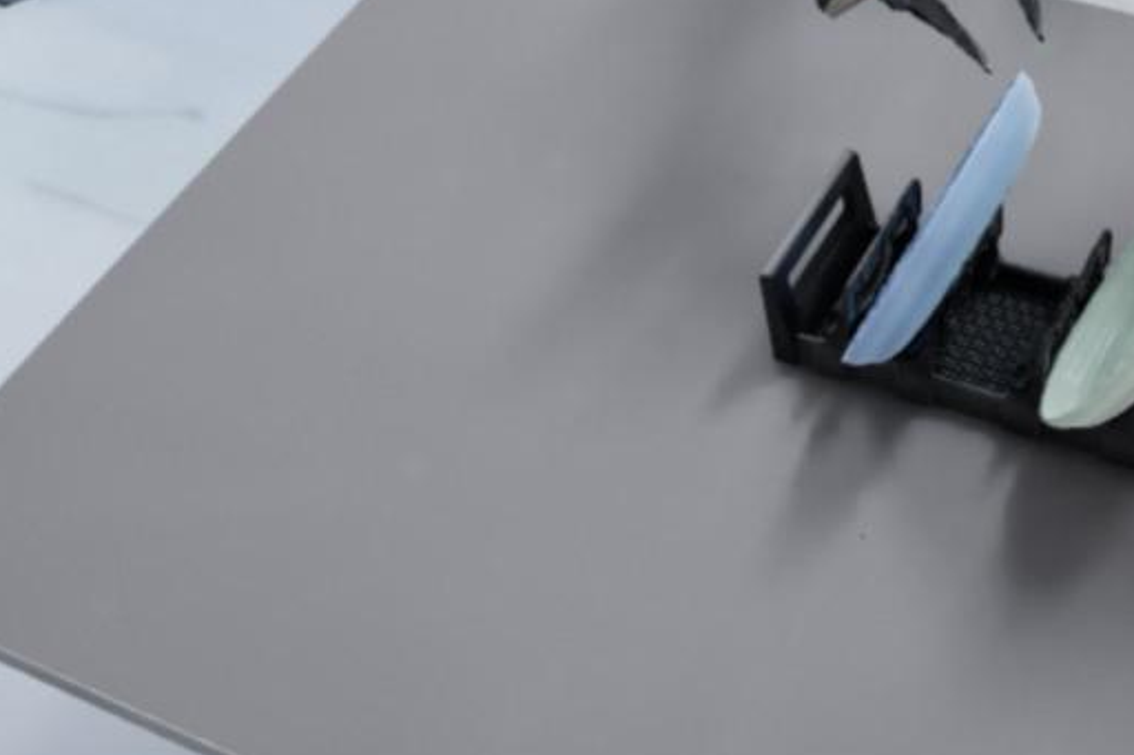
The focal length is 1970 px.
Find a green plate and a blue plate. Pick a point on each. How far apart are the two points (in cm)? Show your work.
Green plate: at (1099, 359), depth ~ 118.9 cm
Blue plate: at (984, 176), depth ~ 106.9 cm
Gap in the image plane ~ 12.1 cm
Depth gap = 118.9 - 106.9 = 12.0 cm
Distance = sqrt(gap in the image plane**2 + depth gap**2) = sqrt(12.1**2 + 12.0**2) = 17.0 cm
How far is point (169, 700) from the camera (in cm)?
114.2
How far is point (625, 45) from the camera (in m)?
1.446
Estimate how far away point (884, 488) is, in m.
1.174
